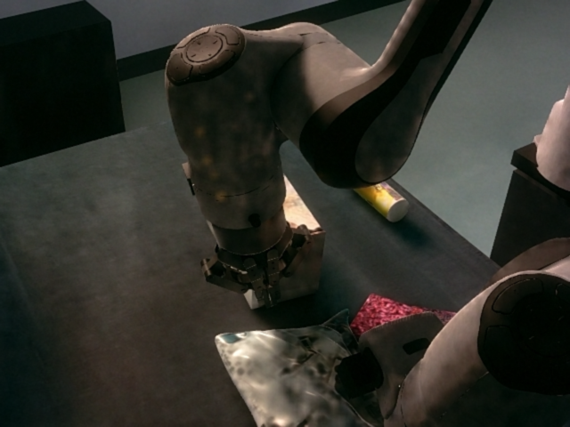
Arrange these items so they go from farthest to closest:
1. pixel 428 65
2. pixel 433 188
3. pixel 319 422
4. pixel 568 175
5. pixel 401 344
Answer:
pixel 433 188 > pixel 568 175 > pixel 319 422 > pixel 428 65 > pixel 401 344

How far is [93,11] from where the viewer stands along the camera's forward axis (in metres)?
2.311

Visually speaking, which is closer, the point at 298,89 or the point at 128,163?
the point at 298,89

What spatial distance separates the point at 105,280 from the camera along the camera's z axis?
92.1 centimetres

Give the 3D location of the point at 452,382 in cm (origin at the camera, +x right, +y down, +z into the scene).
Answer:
(9.5, 9.6, 41.2)

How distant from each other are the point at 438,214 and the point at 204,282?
1417 millimetres

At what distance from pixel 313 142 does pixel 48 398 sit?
0.422 metres

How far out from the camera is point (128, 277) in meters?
0.926

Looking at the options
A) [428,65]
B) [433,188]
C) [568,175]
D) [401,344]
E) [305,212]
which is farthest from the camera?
[433,188]

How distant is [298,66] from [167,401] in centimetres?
38.9

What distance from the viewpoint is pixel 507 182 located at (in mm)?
2357

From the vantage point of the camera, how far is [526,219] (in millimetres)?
1148

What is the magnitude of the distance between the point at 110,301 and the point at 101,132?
165.6 cm

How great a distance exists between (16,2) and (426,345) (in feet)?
7.505

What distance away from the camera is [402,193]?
108.1 cm

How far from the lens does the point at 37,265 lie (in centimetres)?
94.0

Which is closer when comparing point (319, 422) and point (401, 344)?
point (401, 344)

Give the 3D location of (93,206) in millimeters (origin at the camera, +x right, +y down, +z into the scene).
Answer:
(-272, -10, 1038)

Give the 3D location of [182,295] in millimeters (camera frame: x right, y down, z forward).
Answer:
(-128, 102, 904)

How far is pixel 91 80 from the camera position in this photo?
7.632 feet

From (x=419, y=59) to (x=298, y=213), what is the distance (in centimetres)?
33.5

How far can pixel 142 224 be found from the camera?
1009 mm

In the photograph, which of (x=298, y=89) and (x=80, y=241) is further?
(x=80, y=241)
